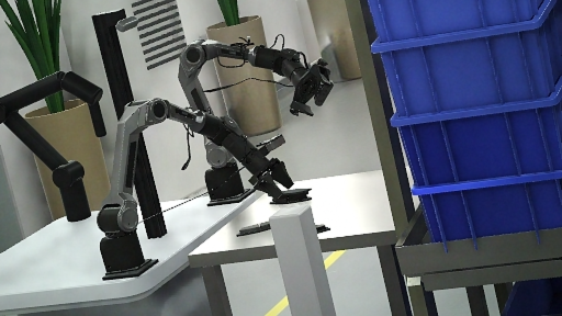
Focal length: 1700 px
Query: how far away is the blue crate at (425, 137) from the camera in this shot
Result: 3.56 m.
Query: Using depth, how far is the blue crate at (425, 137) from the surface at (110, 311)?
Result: 1.17 m.
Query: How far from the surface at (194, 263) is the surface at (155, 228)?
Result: 0.40 m.
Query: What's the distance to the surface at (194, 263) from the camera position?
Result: 4.07 m.
